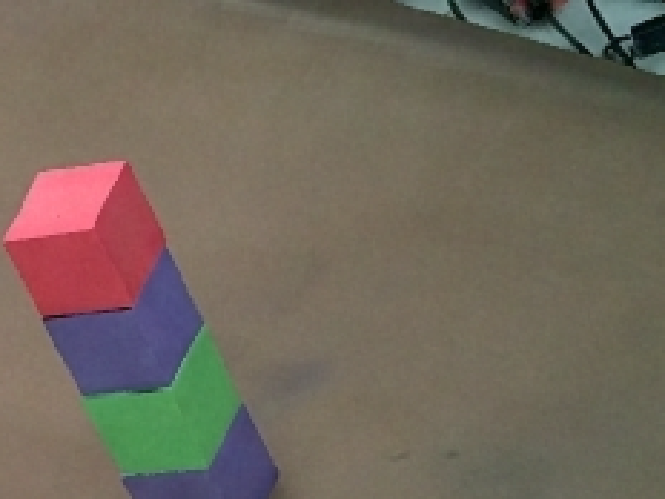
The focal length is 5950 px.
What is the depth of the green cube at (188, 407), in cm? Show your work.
True size ≈ 8.0 cm
Opposite edges: (112, 453), (231, 382)
Size in the image = √((231 - 112)² + (453 - 382)²) = 139 px
Depth = focal length · true size / size in the image = 5950 · 8.0 / 139 = 342.4 cm
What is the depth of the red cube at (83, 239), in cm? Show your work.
True size ≈ 9.3 cm
Opposite edges: (6, 250), (160, 229)
Size in the image = √((160 - 6)² + (250 - 229)²) = 155 px
Depth = focal length · true size / size in the image = 5950 · 9.3 / 155 = 357.0 cm
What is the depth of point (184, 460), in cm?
340.2
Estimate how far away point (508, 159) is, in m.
3.62
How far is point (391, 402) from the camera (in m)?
3.47
